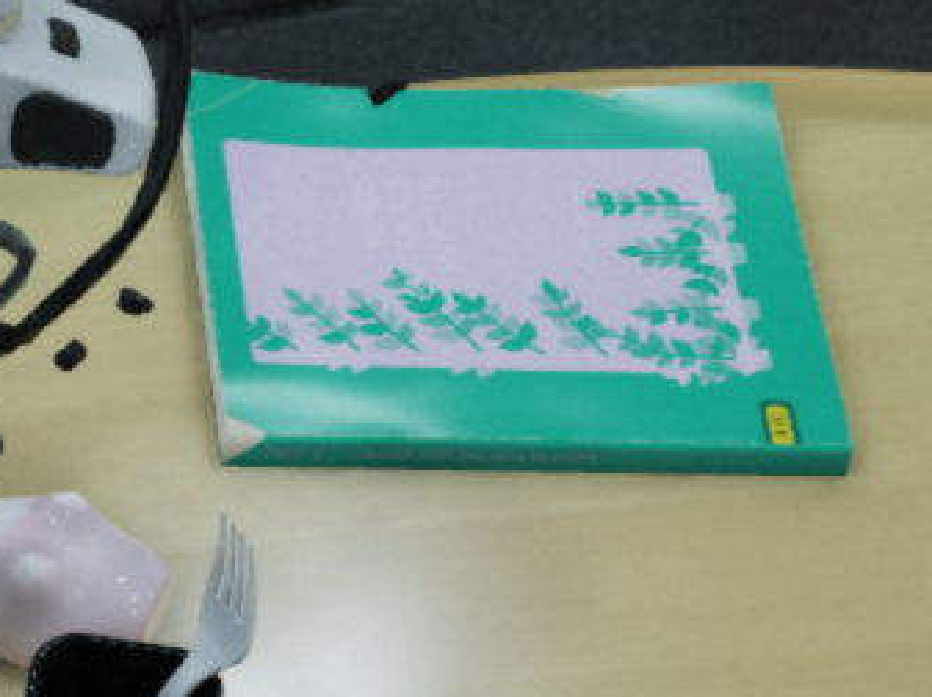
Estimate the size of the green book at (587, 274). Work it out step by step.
True size ≈ 23.3 cm
Edge pixels: (196, 268), (813, 278)
Apparent size = √((813 - 196)² + (278 - 268)²) = 617 px
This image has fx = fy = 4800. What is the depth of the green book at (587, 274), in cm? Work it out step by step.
Depth = focal length × true size / apparent size = 4800 × 23.3 / 617 = 181.3 cm
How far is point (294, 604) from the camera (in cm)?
169.3
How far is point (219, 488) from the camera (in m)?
1.728
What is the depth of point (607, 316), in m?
1.779
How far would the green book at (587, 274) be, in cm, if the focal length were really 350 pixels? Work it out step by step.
Depth = focal length × true size / apparent size = 350 × 23.3 / 617 = 13.2 cm
